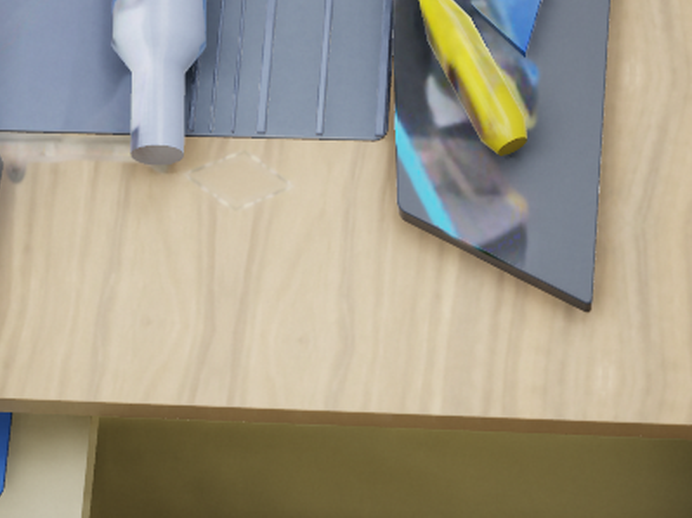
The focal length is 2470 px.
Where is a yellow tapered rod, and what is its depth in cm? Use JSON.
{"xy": [465, 52], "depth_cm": 90.8}
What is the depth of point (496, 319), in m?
0.90
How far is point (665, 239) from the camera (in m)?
0.90
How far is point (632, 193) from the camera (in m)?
0.91
